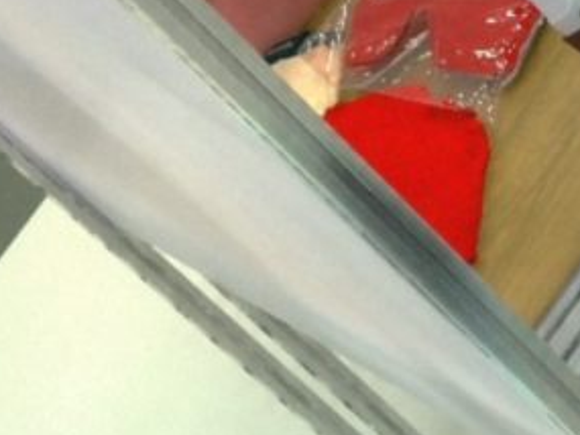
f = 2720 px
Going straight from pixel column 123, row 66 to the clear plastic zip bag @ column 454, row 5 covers 60 cm.
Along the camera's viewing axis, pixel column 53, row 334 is 389 cm out.
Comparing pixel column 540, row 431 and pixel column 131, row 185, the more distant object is pixel column 131, row 185.
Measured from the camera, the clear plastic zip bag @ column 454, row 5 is 241 cm away.
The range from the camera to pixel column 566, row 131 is 227 cm.
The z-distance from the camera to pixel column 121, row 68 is 189 cm.
